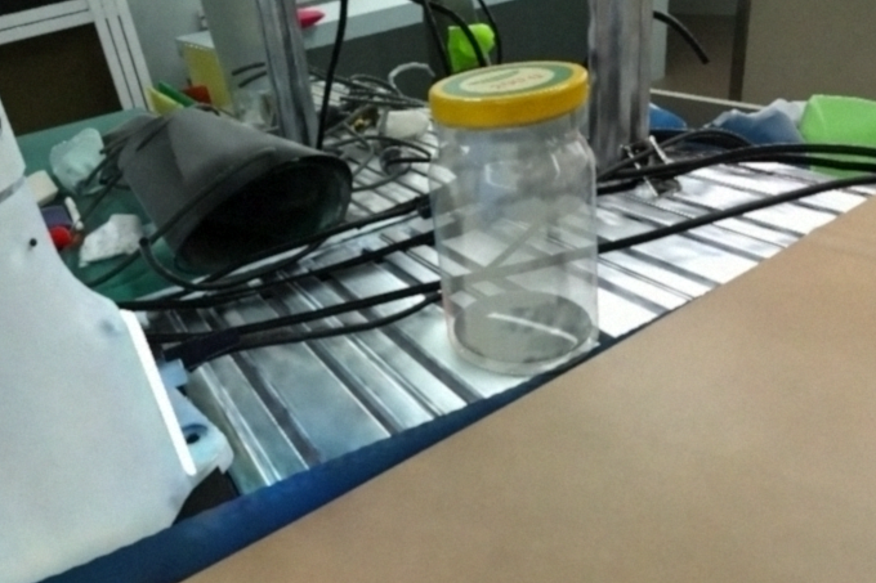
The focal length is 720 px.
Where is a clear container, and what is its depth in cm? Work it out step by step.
Location: (514, 247)
Opposite edges: (510, 128), (516, 374)
Apparent span = √((516 − 510)² + (374 − 128)²) = 246 px
True span ≈ 11.3 cm
Depth = focal length × true span ÷ apparent span = 720 × 11.3 ÷ 246 = 33.1 cm
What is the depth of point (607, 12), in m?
0.485
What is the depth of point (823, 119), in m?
1.102
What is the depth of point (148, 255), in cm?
38.2
